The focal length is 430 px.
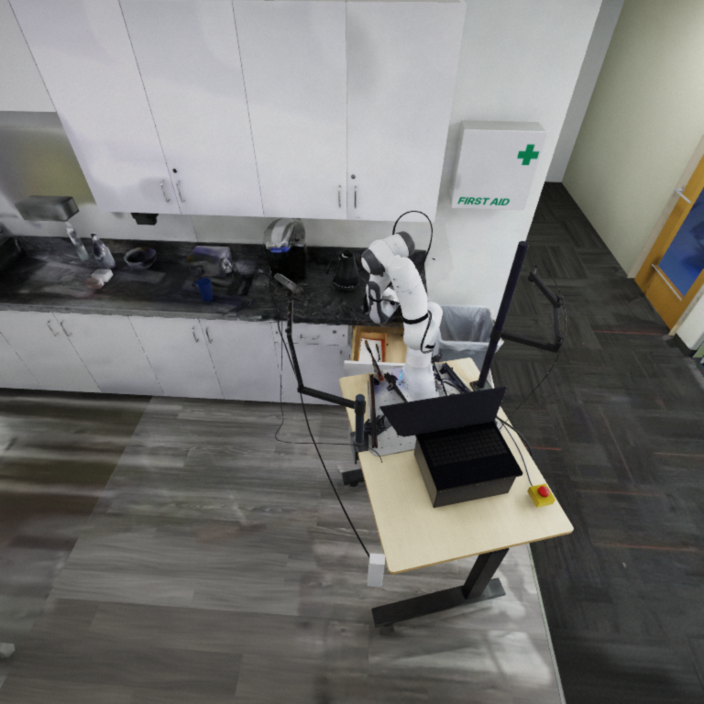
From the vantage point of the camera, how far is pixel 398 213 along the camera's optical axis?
7.359 ft

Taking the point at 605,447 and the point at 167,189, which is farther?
the point at 605,447

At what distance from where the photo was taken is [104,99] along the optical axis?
1953 mm

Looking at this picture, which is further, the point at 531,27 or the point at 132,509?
the point at 132,509

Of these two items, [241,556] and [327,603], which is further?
[241,556]

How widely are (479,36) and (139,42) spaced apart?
1501 mm

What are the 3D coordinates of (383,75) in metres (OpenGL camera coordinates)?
(0.135, 1.182, -1.818)

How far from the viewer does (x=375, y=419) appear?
71.82 inches

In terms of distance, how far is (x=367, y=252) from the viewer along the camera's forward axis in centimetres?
162.6

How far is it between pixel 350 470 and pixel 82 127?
227.4 cm

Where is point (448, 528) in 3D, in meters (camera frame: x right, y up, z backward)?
(0.344, -0.627, -1.511)

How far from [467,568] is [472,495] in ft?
3.13

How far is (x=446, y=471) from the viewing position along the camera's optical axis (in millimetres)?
1501

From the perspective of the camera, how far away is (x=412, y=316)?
165.3 cm

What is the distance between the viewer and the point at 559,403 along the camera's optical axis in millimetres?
3062

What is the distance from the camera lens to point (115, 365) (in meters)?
2.79

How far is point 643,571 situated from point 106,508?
9.839 feet
